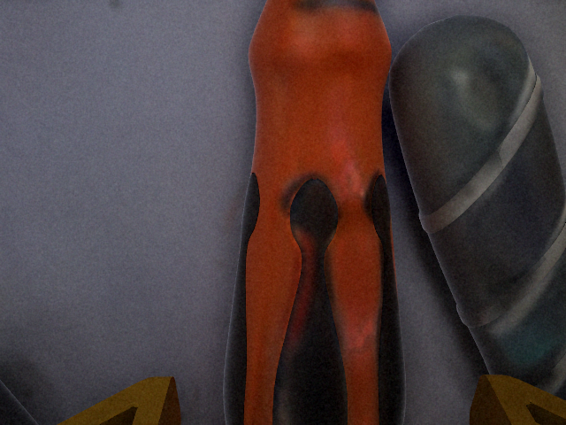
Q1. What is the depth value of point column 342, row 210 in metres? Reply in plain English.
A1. Maybe 0.103 m.

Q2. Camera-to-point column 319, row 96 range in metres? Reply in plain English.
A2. Roughly 0.102 m from the viewpoint.

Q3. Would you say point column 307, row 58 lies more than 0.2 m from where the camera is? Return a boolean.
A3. false

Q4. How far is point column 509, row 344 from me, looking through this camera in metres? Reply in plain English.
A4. Its depth is about 0.117 m.

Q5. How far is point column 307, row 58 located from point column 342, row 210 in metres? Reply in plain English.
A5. Roughly 0.024 m in a straight line.

